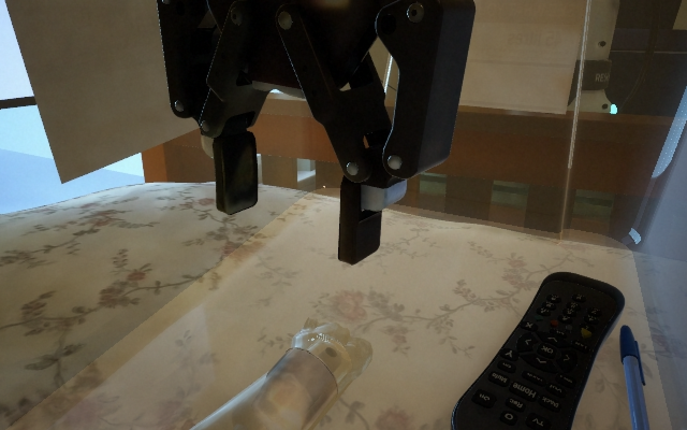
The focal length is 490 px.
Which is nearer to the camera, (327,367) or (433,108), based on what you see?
(433,108)

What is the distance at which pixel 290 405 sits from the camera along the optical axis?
0.232 metres

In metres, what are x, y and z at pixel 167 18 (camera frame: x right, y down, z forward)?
(-0.078, -0.087, 0.218)

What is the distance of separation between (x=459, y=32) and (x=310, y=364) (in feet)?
0.561

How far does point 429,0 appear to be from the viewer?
5.64 inches

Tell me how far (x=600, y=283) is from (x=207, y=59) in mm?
303

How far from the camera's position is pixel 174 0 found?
212 mm

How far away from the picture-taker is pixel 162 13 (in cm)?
21.9

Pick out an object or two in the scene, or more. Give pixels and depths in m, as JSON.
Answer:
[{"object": "blue pen", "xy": [636, 405], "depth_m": 0.268}, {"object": "black remote control", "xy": [563, 328], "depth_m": 0.298}, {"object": "translucent cylinder", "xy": [298, 371], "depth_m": 0.244}]

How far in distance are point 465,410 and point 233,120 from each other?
0.599 ft

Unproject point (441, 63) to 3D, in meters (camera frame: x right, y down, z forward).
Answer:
(0.031, -0.047, 0.153)

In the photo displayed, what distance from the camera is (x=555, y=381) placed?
261 millimetres

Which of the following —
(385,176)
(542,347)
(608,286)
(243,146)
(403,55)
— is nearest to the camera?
(403,55)

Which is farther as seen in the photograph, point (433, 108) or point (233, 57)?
point (233, 57)

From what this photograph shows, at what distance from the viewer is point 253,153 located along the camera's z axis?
245 mm

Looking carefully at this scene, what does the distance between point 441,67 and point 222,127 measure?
0.368 feet

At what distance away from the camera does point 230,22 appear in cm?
19.0

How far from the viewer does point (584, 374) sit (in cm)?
26.7
